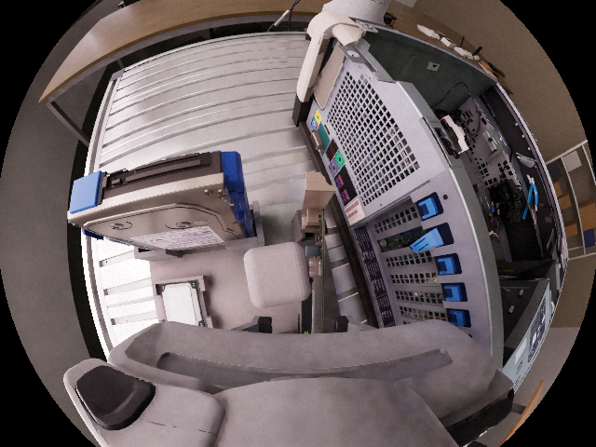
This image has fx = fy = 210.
<question>Should the hand be moved left or right to match up with pixel (214,305)?</question>
<answer>left</answer>
<question>How far must the jaws travel forward to reach the level of pixel (214,305)?</question>
<answer>4.2 centimeters</answer>
<question>How much further along its pointing direction must the tool tip go to reach the level of pixel (194,320)?</question>
<answer>2.3 centimeters</answer>
<question>Could you tell me how far to the left or right pixel (194,320) is from the fingers?</question>
<answer>left by 11.5 centimeters</answer>
<question>Would a 6.1 centimeters advance of the TCP along its approach vector fall short of pixel (204,141)? Yes or no?</question>
<answer>yes</answer>
